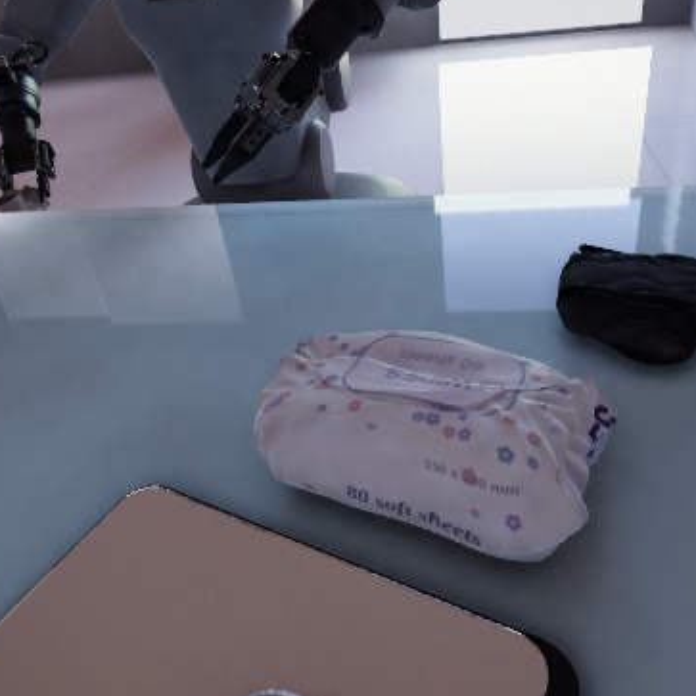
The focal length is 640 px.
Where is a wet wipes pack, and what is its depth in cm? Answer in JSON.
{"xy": [493, 487], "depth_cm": 28.5}
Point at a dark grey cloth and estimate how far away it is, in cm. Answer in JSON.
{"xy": [675, 321], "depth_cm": 43.1}
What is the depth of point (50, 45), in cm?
109.2
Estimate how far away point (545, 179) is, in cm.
182.2
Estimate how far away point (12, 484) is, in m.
0.400
